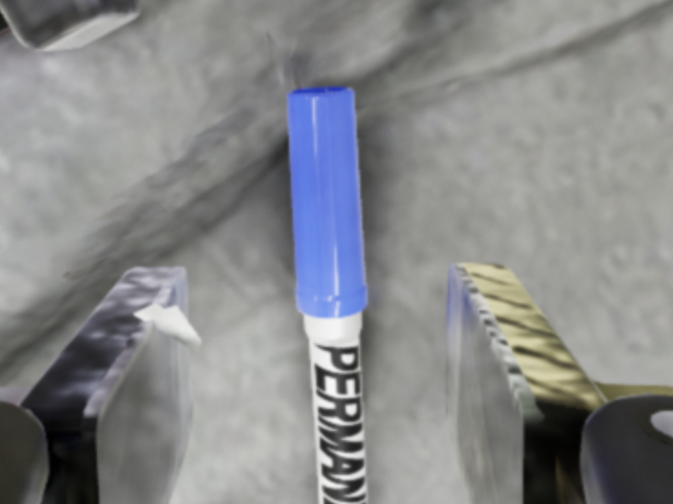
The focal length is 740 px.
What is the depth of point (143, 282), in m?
0.084
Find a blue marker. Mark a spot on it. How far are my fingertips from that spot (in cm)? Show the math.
Where the fingertips would meet: pixel (319, 344), depth ≈ 9.4 cm
Blue marker: pixel (346, 495), depth ≈ 16.2 cm
Forward = object depth - fingertip depth = 16.2 - 9.4 = 6.8 cm
Right of the fingertips ≈ 0.5 cm
Down from the fingertips ≈ 5.1 cm
Straight-line distance = √(forward² + right² + down²) = √(6.8² + 0.5² + 5.1²) = 8.5 cm
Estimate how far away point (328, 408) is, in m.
0.159
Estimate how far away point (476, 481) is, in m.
0.075
